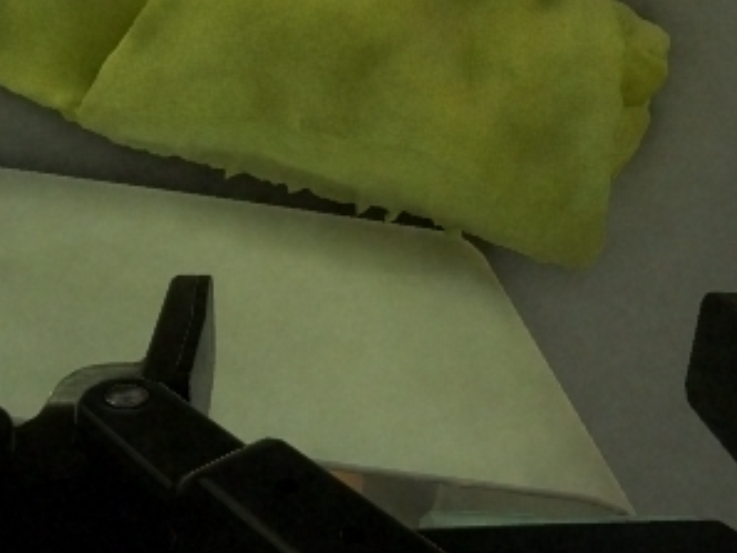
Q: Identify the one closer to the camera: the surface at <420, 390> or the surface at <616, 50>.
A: the surface at <420, 390>
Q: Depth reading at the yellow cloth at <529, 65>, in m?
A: 0.282 meters
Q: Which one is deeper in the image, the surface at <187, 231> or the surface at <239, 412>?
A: the surface at <187, 231>
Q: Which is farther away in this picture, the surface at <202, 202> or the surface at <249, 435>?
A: the surface at <202, 202>
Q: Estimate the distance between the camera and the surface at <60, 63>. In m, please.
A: 0.304 meters
